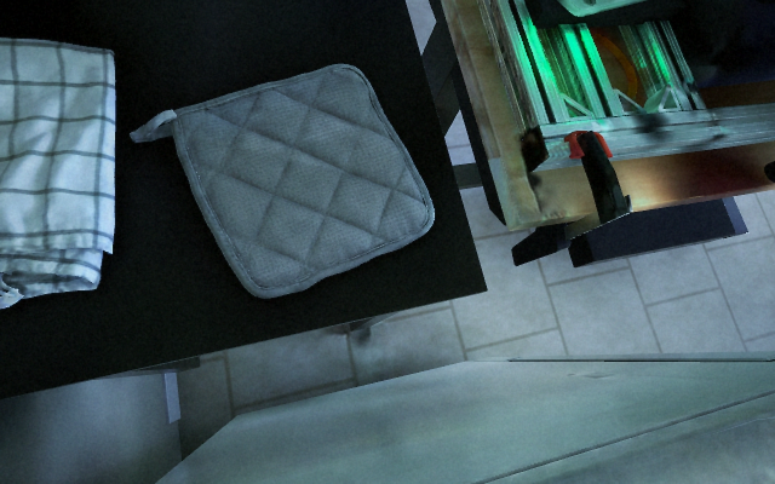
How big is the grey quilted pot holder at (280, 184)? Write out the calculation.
True span ≈ 21.2 cm
Edge pixels: (204, 220), (389, 123)
Apparent span = √((389 - 204)² + (220 - 123)²) = 209 px
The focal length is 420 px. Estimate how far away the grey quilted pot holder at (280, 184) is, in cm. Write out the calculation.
Depth = focal length × true span / apparent span = 420 × 21.2 / 209 = 42.6 cm
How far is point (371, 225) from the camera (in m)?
0.42
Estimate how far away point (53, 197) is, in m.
0.35
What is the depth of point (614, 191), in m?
0.43
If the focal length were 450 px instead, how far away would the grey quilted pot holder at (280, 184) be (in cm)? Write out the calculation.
Depth = focal length × true span / apparent span = 450 × 21.2 / 209 = 45.6 cm
